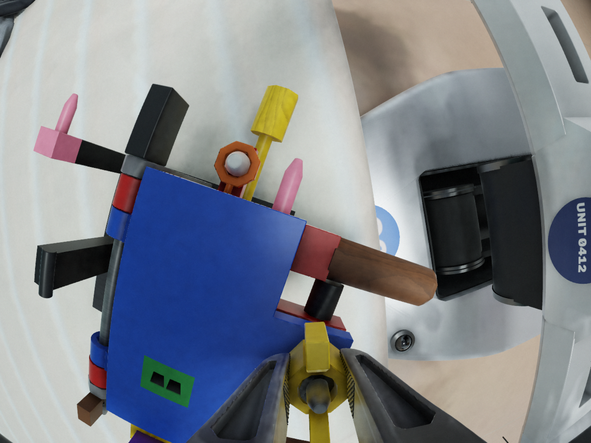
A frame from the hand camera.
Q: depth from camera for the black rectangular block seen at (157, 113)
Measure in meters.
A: 0.100 m
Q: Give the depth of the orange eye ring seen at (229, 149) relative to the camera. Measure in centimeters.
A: 11.0 cm
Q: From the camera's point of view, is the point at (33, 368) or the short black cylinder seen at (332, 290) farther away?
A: The point at (33, 368)
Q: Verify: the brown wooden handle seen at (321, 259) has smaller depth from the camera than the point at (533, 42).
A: Yep
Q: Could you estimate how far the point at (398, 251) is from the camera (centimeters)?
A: 39.5 cm
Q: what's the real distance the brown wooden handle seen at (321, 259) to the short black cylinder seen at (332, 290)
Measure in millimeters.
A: 15 mm
